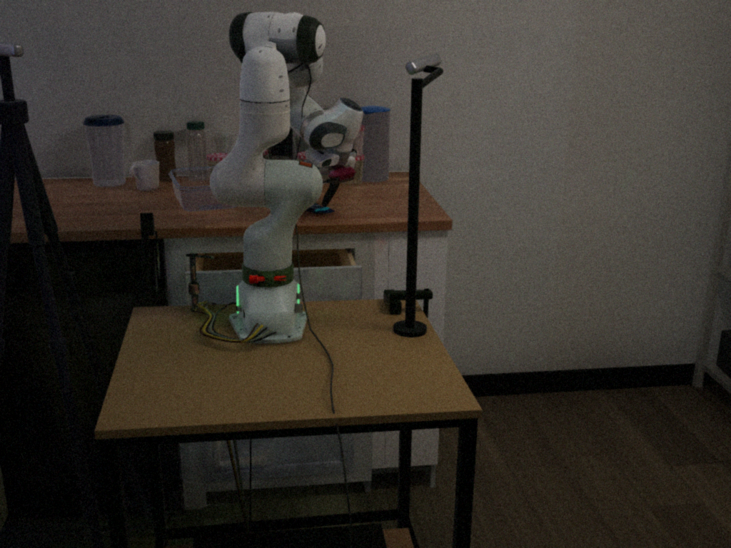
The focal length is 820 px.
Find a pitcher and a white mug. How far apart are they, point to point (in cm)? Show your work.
Pitcher: at (101, 138), depth ≈ 261.7 cm
White mug: at (142, 170), depth ≈ 260.2 cm
Offset across the image ≈ 17.3 cm
Depth offset = 261.7 − 260.2 = 1.5 cm
Total distance = √(offset across the image² + depth offset²) = √(17.3² + 1.5²) = 17.4 cm
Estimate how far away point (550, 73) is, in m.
2.893
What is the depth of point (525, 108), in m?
2.924
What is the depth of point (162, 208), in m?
2.436
